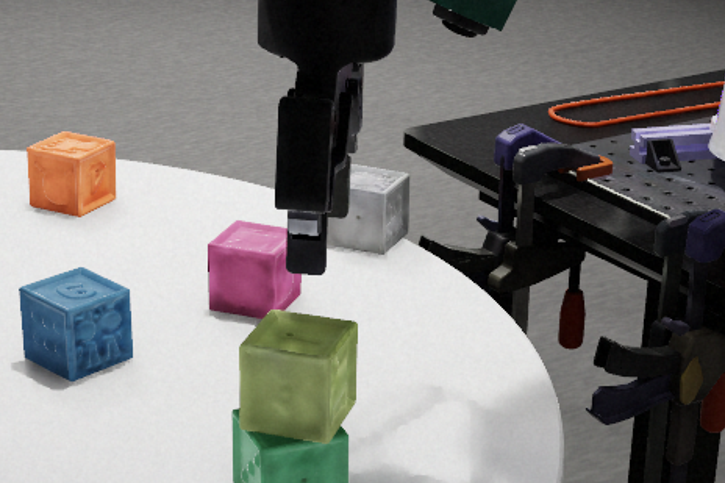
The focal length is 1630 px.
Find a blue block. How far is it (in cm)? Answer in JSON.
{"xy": [83, 338], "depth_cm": 109.4}
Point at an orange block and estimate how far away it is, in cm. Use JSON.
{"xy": [67, 161], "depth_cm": 136.4}
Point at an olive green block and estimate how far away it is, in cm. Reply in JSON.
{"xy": [299, 386], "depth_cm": 91.0}
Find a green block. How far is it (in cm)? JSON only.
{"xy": [263, 472], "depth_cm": 91.5}
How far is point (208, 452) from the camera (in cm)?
101.5
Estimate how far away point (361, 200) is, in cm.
131.1
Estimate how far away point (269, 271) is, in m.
1.18
